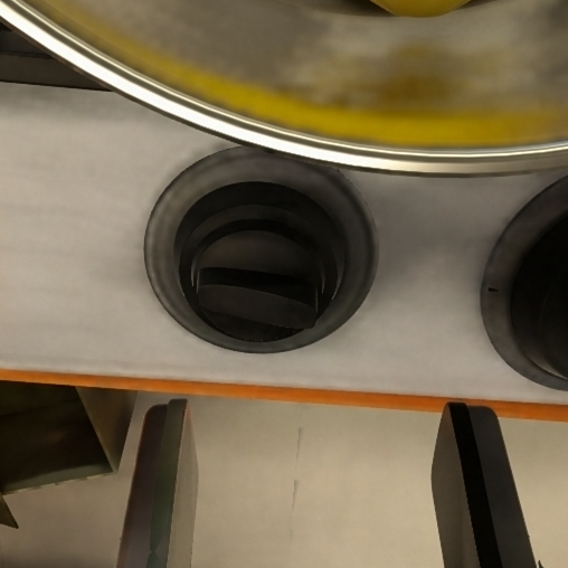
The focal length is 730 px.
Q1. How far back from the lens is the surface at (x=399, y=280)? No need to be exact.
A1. 6 in

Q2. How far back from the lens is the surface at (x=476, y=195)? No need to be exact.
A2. 6 in

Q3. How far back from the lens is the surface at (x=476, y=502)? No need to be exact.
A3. 4 in

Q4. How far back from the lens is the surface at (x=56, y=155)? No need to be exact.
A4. 6 in

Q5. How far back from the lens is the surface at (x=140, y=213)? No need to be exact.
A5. 6 in

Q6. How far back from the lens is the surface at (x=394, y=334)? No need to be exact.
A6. 7 in

